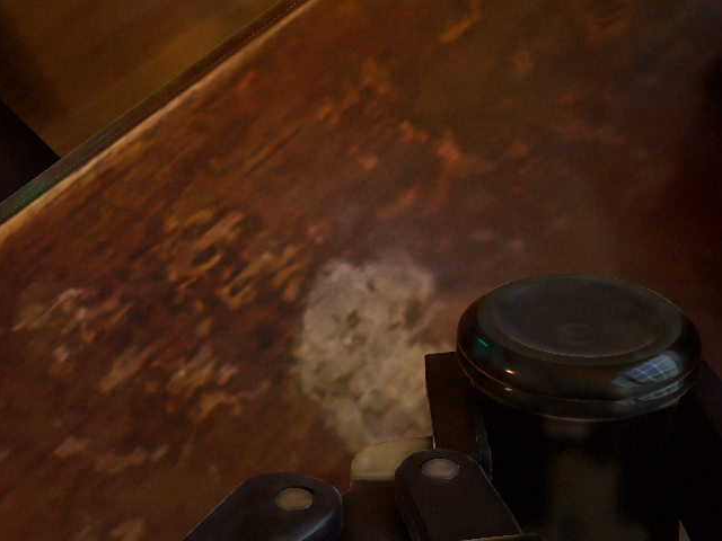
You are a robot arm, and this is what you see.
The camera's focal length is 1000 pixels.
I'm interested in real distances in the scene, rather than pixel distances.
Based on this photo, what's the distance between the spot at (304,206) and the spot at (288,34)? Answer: Measured in 3D, the distance from the spot at (304,206) to the spot at (288,34) is 53mm.
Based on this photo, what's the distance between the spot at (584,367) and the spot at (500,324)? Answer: Measured in 3D, the distance from the spot at (584,367) to the spot at (500,324) is 17mm.
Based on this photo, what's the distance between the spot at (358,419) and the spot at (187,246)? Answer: Measured in 3D, the distance from the spot at (358,419) to the spot at (187,246) is 67mm.
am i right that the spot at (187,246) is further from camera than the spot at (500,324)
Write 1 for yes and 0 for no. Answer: 1
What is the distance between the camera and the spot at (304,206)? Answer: The spot at (304,206) lies at roughly 277mm from the camera.
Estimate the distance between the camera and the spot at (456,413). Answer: Seen from the camera, the spot at (456,413) lies at a depth of 146mm.
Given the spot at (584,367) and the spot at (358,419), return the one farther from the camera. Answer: From the camera's viewpoint, the farther of the spot at (584,367) and the spot at (358,419) is the spot at (358,419).
